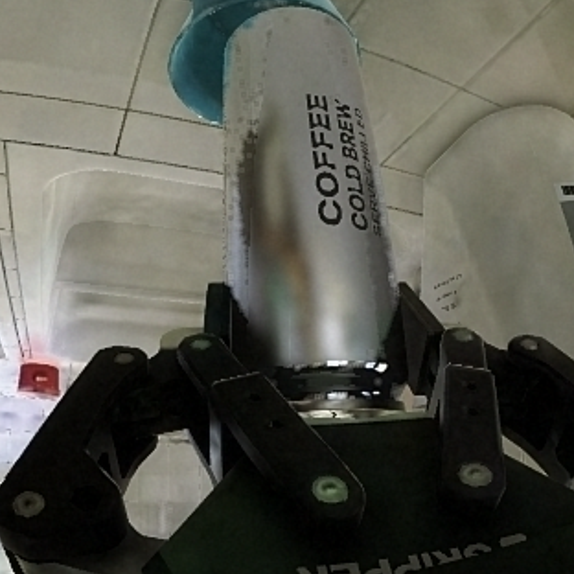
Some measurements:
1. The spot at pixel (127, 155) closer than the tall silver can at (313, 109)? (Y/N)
N
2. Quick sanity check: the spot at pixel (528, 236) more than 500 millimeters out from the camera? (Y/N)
N
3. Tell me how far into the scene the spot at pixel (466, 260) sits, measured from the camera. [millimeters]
369 millimeters
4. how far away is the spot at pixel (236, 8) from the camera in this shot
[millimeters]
265 millimeters
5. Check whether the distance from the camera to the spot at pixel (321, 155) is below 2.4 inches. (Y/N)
N
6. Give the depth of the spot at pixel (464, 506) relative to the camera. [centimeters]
7.4 centimeters
